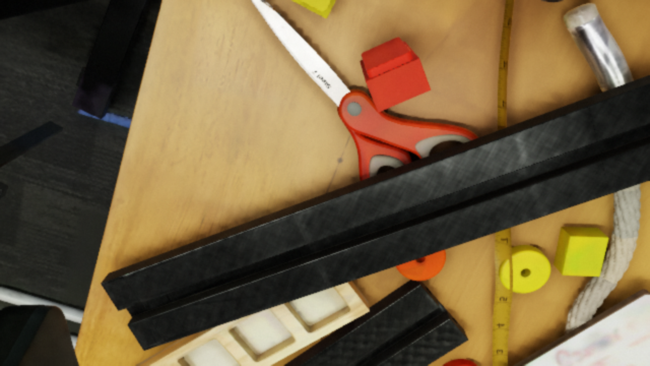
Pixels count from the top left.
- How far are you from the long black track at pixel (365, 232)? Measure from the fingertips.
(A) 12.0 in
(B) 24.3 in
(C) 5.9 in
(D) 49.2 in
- (A)
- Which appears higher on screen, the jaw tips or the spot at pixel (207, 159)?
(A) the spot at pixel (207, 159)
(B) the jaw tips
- (A)
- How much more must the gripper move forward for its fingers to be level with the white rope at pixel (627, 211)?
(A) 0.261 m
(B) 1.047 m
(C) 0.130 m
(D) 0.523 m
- (A)
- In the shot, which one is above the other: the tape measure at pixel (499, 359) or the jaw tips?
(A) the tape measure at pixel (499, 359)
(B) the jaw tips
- (B)
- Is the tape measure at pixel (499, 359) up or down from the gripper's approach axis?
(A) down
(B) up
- (A)
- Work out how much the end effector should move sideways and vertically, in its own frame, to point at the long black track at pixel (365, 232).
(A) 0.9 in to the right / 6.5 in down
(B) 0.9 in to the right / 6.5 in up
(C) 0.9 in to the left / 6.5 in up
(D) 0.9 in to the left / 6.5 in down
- (A)
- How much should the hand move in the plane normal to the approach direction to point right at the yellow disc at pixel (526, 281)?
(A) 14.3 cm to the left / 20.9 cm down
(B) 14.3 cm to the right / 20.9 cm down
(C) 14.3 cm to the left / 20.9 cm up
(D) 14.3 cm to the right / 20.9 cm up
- (B)
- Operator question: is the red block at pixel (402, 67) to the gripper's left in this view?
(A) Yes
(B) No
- (B)
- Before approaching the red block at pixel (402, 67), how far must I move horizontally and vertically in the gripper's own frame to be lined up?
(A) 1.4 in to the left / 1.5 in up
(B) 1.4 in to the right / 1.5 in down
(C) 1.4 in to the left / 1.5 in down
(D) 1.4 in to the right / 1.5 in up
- (B)
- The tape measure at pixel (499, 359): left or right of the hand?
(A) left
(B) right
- (B)
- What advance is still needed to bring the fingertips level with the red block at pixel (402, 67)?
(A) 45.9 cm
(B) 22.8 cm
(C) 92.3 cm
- (B)
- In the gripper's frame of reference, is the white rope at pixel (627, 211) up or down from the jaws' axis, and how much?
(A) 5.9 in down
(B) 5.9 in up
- (A)
